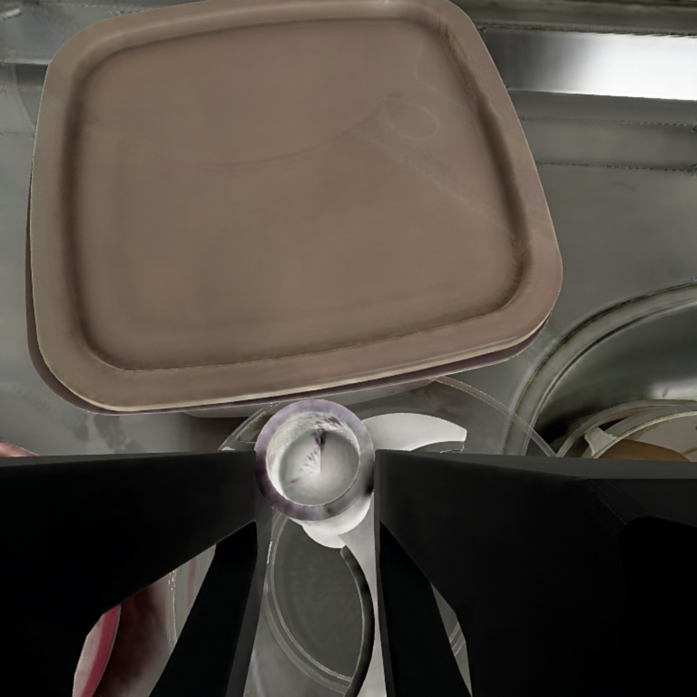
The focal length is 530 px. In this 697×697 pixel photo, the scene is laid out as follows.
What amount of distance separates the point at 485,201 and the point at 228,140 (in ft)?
0.301

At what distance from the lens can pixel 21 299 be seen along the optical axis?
0.253 metres

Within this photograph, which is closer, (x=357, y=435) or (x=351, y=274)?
(x=357, y=435)

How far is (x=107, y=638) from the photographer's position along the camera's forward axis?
0.576 feet

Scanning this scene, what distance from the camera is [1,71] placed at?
0.968 ft

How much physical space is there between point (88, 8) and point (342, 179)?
0.673 feet

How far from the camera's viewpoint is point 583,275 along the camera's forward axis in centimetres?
25.9

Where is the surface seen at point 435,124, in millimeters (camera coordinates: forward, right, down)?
(191, 31, -80)

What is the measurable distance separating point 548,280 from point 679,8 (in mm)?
222

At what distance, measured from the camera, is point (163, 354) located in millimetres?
157

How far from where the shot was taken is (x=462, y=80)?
199 millimetres

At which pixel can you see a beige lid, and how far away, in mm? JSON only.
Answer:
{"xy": [408, 213], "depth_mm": 176}

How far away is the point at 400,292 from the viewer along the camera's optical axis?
0.165m

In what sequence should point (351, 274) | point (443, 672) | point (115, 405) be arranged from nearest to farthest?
point (443, 672), point (115, 405), point (351, 274)

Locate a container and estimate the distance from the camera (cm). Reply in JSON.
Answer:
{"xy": [36, 357], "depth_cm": 15.7}

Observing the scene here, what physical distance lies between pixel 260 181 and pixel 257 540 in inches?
5.30

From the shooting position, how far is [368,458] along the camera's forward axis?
7.5 cm

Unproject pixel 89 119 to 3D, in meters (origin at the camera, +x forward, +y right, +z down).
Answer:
(0.191, -0.093, -0.082)

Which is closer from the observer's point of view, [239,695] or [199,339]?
[239,695]
